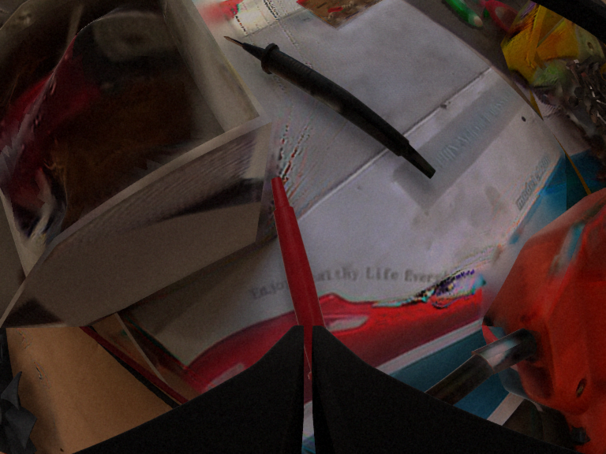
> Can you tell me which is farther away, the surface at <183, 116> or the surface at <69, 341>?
surface at <69, 341>
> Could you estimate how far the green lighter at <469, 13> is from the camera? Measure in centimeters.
18.3
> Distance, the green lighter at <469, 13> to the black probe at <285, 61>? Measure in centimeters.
19.4
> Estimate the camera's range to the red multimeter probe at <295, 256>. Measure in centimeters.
12.4
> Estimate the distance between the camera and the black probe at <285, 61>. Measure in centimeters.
14.2
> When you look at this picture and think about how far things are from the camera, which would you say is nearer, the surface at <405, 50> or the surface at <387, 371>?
surface at <387, 371>
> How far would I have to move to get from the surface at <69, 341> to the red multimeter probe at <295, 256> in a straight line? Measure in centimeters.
13.6
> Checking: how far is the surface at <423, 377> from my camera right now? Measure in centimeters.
11.9
